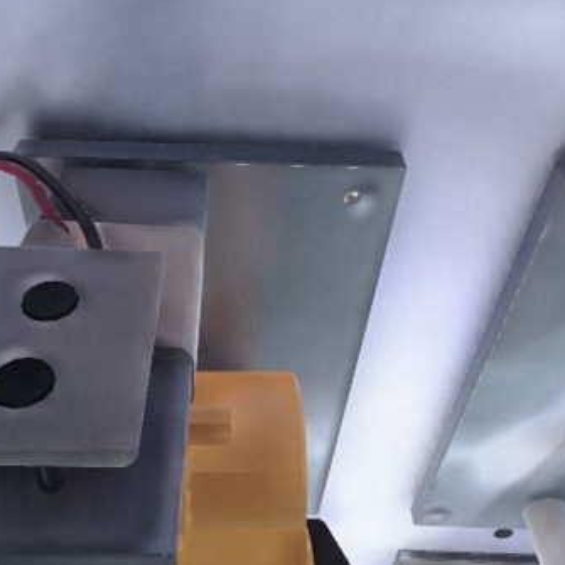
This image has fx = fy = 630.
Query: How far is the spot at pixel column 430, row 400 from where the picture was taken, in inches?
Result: The camera is 6.6 inches from the spot at pixel column 430, row 400.
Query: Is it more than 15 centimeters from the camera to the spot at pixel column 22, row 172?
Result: No
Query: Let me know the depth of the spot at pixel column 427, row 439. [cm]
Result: 18.0 centimeters or so.
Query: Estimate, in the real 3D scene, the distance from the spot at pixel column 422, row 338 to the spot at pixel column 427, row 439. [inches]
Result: It comes to 1.6 inches.
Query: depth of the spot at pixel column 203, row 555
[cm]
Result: I'd estimate 8.1 centimeters.
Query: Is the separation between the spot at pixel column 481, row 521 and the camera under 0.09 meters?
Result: No
